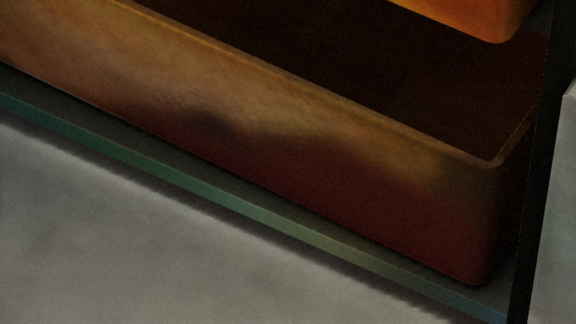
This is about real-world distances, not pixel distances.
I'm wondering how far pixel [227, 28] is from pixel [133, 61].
around 93 mm
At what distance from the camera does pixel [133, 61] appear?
around 957 mm
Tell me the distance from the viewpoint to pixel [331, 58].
around 1023 mm
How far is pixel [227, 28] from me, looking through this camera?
around 1037 mm
